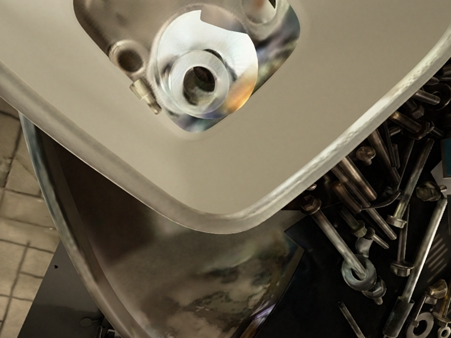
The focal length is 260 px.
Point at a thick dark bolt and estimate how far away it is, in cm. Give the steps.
Position in the image: (420, 126)
Edges: (389, 119), (428, 133)
Apparent span = sqrt((428 - 389)^2 + (133 - 119)^2) = 41 px
Real span: about 2.4 cm
Depth = focal length * real span / apparent span = 260 * 2.4 / 41 = 15.2 cm
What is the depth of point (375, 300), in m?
0.181
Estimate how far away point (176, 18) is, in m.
0.105
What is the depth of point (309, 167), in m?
0.064
